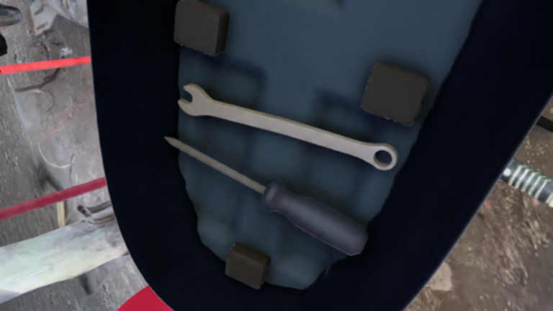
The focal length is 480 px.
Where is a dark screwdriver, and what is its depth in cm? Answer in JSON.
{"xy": [331, 229], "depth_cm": 29.5}
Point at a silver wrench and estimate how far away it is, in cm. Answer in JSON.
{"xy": [316, 137], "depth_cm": 28.9}
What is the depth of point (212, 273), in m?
0.375
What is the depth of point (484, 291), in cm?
98.2
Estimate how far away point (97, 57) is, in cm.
29.1
